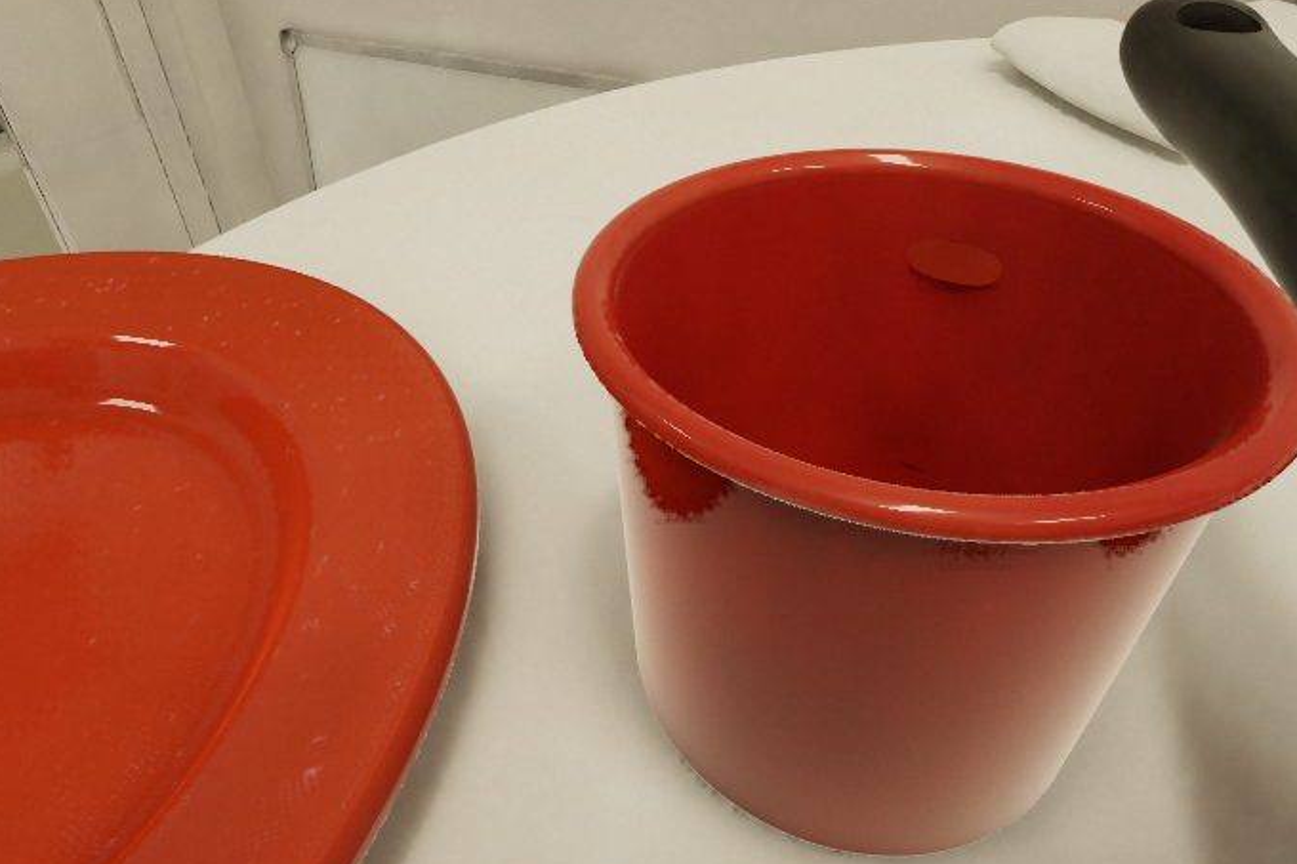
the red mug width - 0.087 m.
